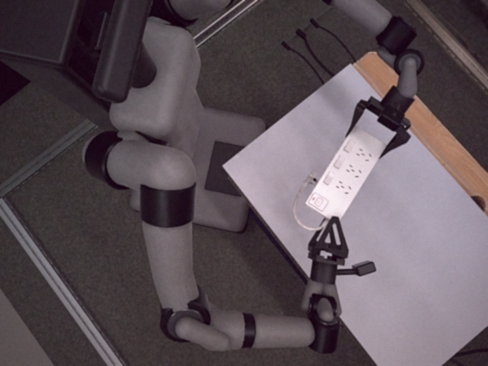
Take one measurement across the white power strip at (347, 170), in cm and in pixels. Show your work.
Physical size ≈ 21.7 cm
Opposite edges: (320, 214), (370, 134)
Apparent size = √((370 - 320)² + (214 - 134)²) = 94 px
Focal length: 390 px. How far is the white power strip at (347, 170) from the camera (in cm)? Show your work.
Depth = focal length · physical size / apparent size = 390 · 21.7 / 94 = 90.0 cm
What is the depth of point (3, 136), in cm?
178.3
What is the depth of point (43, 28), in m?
0.536
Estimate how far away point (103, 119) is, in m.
0.849
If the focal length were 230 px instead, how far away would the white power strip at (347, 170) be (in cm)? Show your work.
Depth = focal length · physical size / apparent size = 230 · 21.7 / 94 = 53.1 cm
